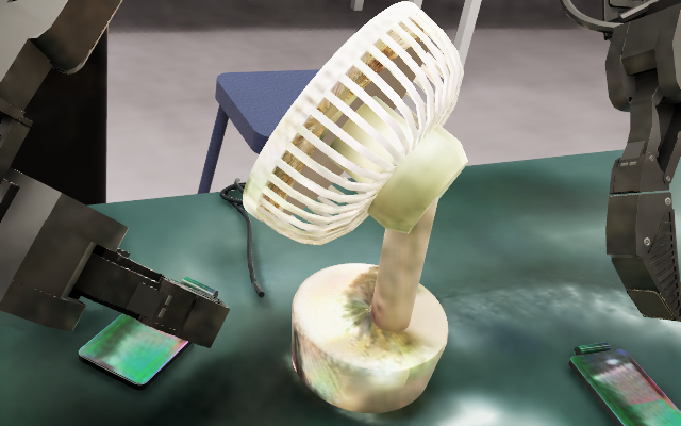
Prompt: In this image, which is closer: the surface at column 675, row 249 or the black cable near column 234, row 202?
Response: the surface at column 675, row 249

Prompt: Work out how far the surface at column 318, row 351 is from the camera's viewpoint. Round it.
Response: 47 centimeters

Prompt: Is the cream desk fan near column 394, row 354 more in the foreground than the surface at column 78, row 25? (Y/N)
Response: N

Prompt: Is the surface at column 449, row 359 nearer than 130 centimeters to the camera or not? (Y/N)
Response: Y

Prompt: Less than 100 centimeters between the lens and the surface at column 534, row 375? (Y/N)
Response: Y

